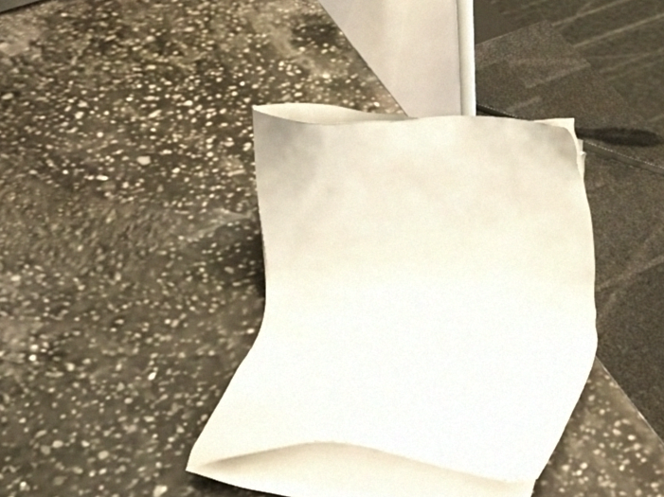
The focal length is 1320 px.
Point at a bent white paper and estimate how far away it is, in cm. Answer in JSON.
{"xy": [486, 270], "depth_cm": 40.7}
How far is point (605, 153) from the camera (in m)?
1.761
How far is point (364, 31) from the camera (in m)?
1.090
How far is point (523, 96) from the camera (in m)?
1.859
